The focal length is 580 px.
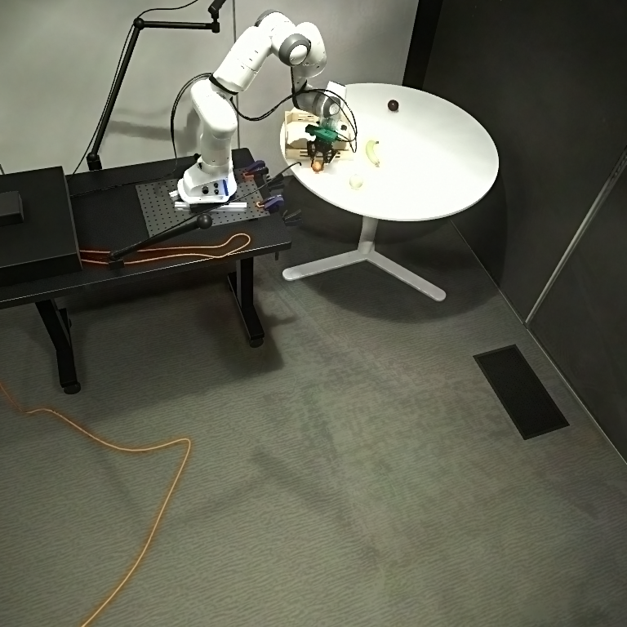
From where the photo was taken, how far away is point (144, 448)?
246.8 cm

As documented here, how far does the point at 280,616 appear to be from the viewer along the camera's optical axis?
6.939ft

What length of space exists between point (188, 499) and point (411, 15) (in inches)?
103.43

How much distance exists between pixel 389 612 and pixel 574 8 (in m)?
2.39

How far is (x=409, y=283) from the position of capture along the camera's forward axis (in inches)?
123.06

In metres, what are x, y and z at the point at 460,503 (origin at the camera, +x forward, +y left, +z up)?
(2.425, -0.608, -0.787)

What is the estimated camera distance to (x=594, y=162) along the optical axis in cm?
232.7

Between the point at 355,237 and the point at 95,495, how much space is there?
74.64 inches

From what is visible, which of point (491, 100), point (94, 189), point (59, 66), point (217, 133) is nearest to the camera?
point (217, 133)

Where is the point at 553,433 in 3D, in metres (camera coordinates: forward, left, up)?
(2.657, -1.093, -0.547)

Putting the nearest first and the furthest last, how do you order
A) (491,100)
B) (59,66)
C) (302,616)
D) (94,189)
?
1. (302,616)
2. (94,189)
3. (59,66)
4. (491,100)

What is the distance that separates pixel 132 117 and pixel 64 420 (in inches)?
59.78

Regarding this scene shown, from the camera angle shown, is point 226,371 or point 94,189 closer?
point 94,189

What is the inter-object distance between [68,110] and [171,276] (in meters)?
0.93

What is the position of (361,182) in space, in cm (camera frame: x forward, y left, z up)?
(243.0, -19.8, 54.5)

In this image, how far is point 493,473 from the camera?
2.52 meters

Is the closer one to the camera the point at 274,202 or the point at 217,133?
the point at 217,133

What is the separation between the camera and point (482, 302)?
311.0 centimetres

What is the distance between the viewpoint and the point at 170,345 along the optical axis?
2.79 meters

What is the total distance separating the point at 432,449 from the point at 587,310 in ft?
3.00

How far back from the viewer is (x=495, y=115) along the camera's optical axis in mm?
2852

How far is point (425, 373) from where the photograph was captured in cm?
280.7

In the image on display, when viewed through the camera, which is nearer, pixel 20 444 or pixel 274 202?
pixel 274 202
